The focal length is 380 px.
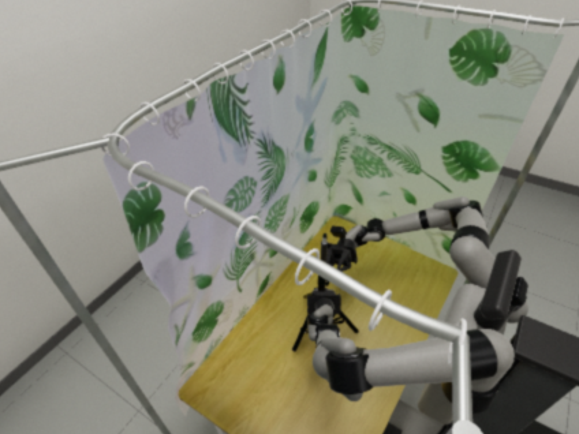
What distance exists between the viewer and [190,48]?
227.7cm

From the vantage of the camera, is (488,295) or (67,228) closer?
(488,295)

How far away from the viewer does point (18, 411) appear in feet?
6.083

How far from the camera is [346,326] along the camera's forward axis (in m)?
1.392

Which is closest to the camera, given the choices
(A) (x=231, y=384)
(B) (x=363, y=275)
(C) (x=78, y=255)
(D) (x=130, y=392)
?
(A) (x=231, y=384)

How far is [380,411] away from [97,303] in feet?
6.093

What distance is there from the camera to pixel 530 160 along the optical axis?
1.255 meters

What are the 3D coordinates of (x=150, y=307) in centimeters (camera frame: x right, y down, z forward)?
(-87.0, 57.3, 232.0)

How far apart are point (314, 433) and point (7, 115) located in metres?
1.691

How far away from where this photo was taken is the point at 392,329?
138.4cm

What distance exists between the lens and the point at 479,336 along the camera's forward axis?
0.707m

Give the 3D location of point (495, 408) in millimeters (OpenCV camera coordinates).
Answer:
(509, 478, 949)

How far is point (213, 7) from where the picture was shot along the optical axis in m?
2.331

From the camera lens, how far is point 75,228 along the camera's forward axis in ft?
6.528

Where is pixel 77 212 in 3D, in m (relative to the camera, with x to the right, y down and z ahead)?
(-1.130, -0.023, 1.964)

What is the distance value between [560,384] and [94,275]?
2.233 m

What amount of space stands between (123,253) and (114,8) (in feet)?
4.464

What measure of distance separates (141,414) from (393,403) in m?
1.329

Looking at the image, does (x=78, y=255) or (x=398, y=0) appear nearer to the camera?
(x=398, y=0)

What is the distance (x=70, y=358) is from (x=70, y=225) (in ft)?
2.524

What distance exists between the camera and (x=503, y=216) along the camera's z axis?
1.416 m

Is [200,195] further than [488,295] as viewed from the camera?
No

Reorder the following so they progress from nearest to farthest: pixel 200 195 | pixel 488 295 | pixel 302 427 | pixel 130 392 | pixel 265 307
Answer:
pixel 200 195
pixel 488 295
pixel 302 427
pixel 265 307
pixel 130 392
